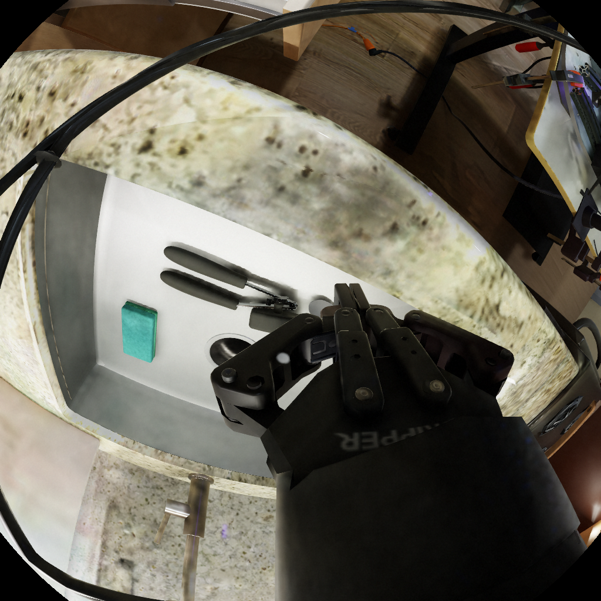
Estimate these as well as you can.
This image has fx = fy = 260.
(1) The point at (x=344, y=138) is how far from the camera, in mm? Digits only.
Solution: 137
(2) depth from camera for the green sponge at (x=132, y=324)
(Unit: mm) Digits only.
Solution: 350
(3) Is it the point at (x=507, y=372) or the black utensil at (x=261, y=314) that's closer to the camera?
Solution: point at (x=507, y=372)
